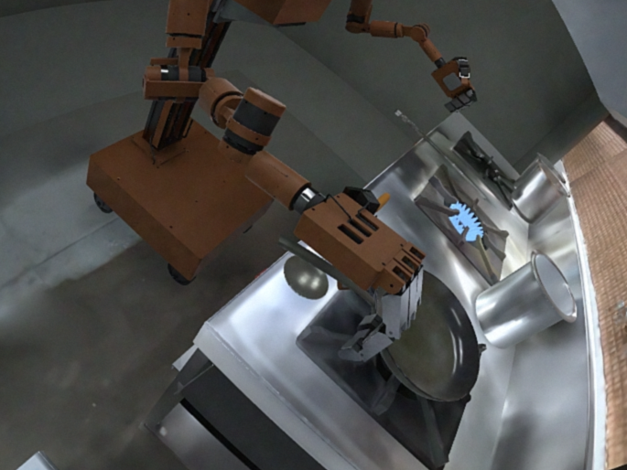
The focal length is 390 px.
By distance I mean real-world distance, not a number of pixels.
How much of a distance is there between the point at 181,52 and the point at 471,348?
2.782ft

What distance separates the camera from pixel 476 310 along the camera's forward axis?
94.8 centimetres

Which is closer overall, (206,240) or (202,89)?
(202,89)

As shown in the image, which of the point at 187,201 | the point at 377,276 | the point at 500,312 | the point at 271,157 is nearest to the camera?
the point at 377,276

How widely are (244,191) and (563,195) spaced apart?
53.60 inches

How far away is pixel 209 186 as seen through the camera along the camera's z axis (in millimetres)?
1537

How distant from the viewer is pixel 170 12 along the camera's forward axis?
2.156 ft

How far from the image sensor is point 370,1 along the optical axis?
1341 millimetres

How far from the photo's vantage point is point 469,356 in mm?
737

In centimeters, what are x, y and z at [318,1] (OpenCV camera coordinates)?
(2.4, -70.0, 102.4)

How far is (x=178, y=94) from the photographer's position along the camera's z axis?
711 mm

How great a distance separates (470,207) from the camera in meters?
1.310

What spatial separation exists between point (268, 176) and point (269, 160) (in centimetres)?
2.7

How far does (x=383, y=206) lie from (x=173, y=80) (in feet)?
1.872

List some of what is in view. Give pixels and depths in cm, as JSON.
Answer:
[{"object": "burner grate", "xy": [461, 150], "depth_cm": 158.8}, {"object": "steel pot", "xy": [548, 291], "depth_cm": 93.4}]

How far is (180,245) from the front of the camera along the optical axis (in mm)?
1316

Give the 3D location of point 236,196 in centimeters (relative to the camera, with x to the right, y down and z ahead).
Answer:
(-31.6, -16.3, 158.3)

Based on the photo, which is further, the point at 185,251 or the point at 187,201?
the point at 187,201
